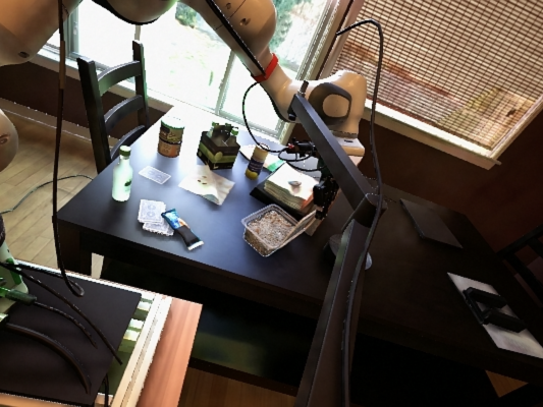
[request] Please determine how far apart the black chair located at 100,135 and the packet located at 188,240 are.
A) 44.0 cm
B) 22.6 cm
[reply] A
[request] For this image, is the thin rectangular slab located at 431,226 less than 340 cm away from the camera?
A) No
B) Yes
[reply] B
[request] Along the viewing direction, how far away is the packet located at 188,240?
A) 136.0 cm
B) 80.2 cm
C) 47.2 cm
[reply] B
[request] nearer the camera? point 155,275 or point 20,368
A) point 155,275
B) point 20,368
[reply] B
